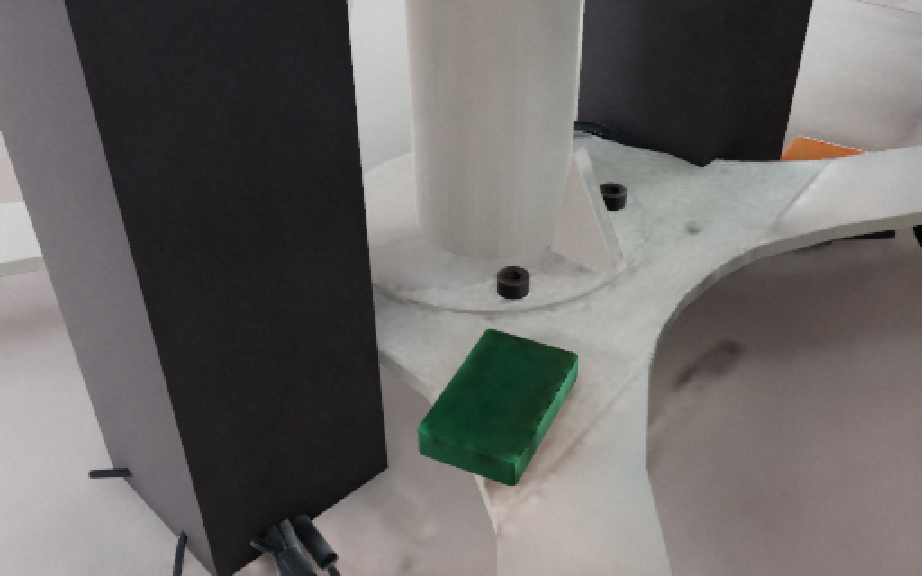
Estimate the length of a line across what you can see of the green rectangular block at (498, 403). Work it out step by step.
Real size ≈ 6.6 cm
Opposite edges: (452, 377), (547, 431)
Apparent size = sqrt((547 - 452)^2 + (431 - 377)^2) = 109 px
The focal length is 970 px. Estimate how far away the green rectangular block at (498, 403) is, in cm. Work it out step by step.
Depth = focal length * real size / apparent size = 970 * 6.6 / 109 = 58.7 cm
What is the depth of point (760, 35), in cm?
80.2
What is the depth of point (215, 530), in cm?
58.9
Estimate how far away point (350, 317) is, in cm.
59.2
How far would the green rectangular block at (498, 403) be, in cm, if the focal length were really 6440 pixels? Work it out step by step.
Depth = focal length * real size / apparent size = 6440 * 6.6 / 109 = 389.9 cm
